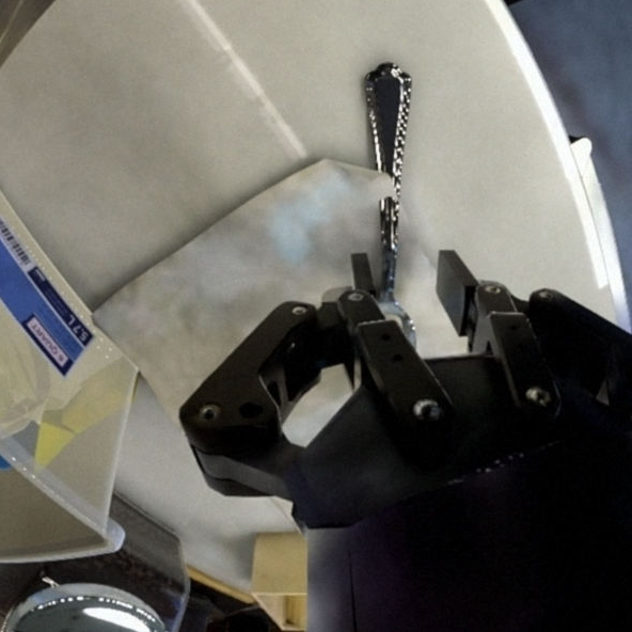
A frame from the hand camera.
How far do you reckon pixel (414, 411) is from the silver spoon at (386, 78) in centimeters? Round it.
14

What distance separates pixel (471, 282) from pixel (258, 421) in centimeters? Round it.
9

How far does the silver spoon at (386, 78) lie from the point of view of this shot in centimeters? Round it.
15

Determine whether pixel (298, 562) is located at a distance greater than 52 cm from the camera. Yes or no?
No

Calculate the distance from pixel (435, 392) to pixel (361, 261). I need it in centimeters. Round it.
9

What's farther from the viewpoint: pixel (406, 294) or pixel (414, 411)?
pixel (406, 294)

What depth does the camera see pixel (471, 282) at in centimeters? Round it.
14

